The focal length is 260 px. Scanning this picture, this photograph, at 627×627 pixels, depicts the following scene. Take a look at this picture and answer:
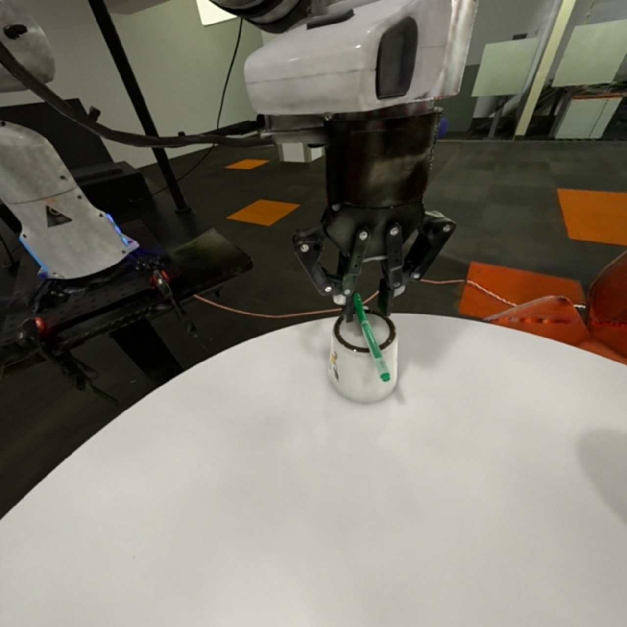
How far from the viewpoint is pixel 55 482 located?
294 mm

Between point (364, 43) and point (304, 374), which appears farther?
point (304, 374)

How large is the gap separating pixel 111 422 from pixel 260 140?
0.388m

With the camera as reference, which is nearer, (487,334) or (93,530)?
(93,530)

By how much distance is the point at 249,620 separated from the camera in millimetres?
205

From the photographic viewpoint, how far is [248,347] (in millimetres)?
423

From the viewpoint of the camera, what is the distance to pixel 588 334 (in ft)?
2.423

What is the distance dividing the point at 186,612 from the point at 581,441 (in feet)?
1.348

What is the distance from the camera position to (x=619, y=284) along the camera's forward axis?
64.5 centimetres

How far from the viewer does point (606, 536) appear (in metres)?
0.222

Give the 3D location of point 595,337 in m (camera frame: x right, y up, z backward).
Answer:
(0.808, -0.068, -0.741)

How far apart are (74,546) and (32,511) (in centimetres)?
7.4

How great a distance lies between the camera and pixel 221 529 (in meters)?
0.249

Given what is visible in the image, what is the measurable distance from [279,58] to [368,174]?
7.6 centimetres

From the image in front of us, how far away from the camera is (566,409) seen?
11.98 inches

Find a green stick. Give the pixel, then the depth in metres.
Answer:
(375, 349), 0.269 metres

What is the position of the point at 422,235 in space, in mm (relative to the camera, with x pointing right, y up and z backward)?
(101, 72, -238)

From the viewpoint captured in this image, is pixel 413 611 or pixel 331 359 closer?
pixel 413 611
